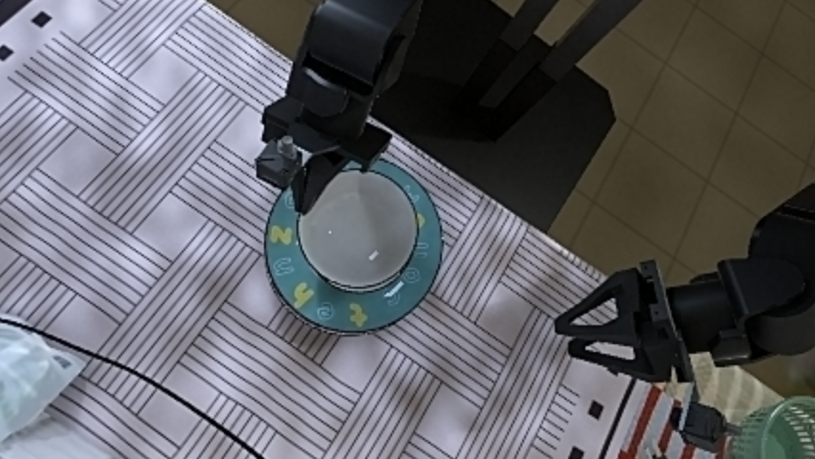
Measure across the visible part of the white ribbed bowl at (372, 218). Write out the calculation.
Actual span ≈ 11.7 cm
Edges: (315, 271), (404, 191)
Apparent span = √((404 − 315)² + (271 − 191)²) = 120 px
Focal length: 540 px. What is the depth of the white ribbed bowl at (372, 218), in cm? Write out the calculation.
Depth = focal length × actual span ÷ apparent span = 540 × 11.7 ÷ 120 = 52.6 cm
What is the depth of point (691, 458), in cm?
66.7
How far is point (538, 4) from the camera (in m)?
0.911
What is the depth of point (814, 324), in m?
0.421
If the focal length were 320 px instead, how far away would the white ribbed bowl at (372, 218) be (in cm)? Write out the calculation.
Depth = focal length × actual span ÷ apparent span = 320 × 11.7 ÷ 120 = 31.2 cm
